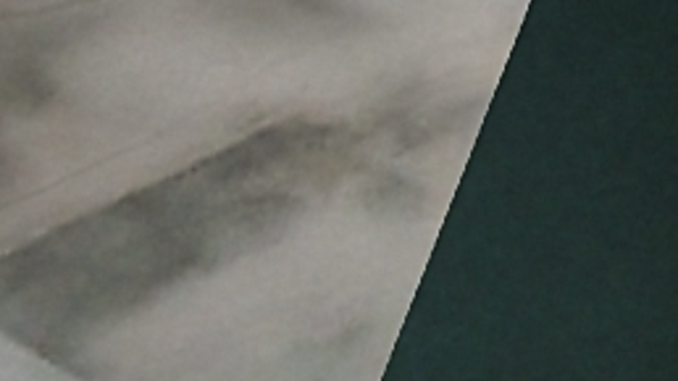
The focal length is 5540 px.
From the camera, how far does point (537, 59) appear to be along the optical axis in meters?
2.159

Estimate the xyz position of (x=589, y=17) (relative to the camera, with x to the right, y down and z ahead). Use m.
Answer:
(0.098, -0.068, 2.171)

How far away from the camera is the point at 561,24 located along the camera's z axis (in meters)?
2.169

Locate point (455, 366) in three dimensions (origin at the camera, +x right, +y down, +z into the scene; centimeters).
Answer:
(4.4, 6.6, 207.9)

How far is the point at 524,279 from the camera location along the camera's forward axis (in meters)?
2.101

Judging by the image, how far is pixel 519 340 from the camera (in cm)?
208.5

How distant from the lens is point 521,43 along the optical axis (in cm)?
216.4

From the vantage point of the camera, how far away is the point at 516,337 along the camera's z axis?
6.844 ft

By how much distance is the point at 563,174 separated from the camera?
212.8cm

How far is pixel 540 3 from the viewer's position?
85.61 inches

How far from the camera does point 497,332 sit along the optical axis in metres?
2.087
